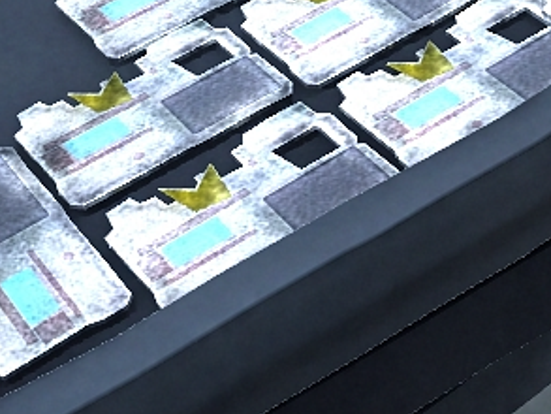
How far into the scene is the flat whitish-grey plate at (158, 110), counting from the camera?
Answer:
32.3 centimetres
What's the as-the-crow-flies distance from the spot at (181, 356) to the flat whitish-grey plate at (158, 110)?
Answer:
9.8 centimetres
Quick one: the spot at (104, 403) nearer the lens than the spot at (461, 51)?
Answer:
Yes
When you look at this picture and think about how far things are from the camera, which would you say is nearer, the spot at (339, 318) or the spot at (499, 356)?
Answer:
The spot at (339, 318)
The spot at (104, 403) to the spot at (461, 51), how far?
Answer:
14.5 centimetres
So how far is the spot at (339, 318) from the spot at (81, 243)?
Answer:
6.8 centimetres
